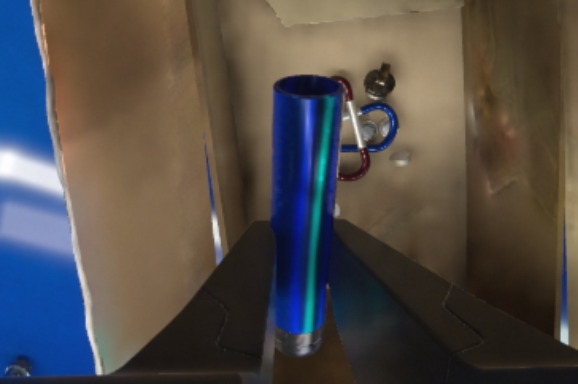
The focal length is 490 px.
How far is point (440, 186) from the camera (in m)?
0.22
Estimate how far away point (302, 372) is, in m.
0.20
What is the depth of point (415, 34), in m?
0.21
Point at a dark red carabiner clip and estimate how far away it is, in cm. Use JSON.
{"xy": [358, 176], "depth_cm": 21.0}
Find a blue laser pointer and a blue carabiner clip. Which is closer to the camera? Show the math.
Blue laser pointer: at (307, 210), depth ~ 9.2 cm
Blue carabiner clip: at (381, 145), depth ~ 21.0 cm
Depths: 9.2 < 21.0
Closer to the camera: blue laser pointer
